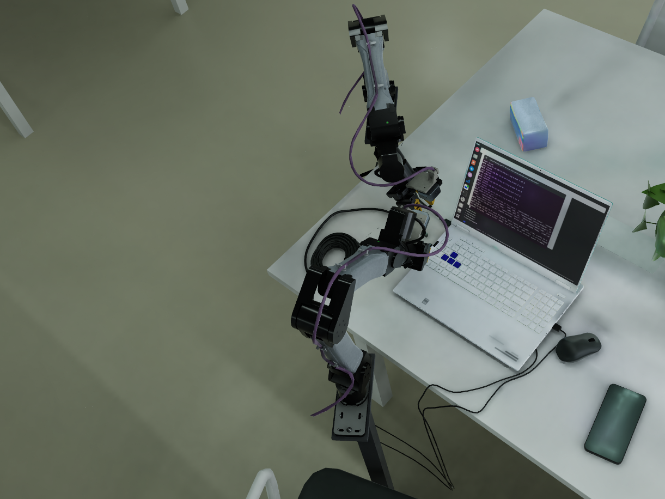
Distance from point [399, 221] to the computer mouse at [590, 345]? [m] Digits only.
0.51
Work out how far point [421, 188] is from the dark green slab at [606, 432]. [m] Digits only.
0.67
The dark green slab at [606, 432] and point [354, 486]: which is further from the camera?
point [354, 486]
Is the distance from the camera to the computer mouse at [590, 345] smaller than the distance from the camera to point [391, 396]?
yes
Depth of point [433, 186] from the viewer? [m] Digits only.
1.92
